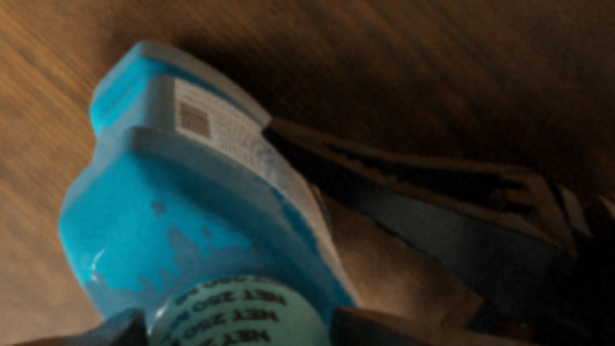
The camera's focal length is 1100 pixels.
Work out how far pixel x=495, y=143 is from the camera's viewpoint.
That's 337 mm.
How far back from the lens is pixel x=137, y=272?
Around 195 mm.
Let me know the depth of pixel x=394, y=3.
Somewhere near 322 mm.
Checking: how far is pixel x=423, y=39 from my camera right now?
I'd say 326 mm.
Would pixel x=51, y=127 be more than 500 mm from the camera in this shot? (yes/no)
no
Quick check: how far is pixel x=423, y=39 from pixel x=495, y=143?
About 39 mm apart.
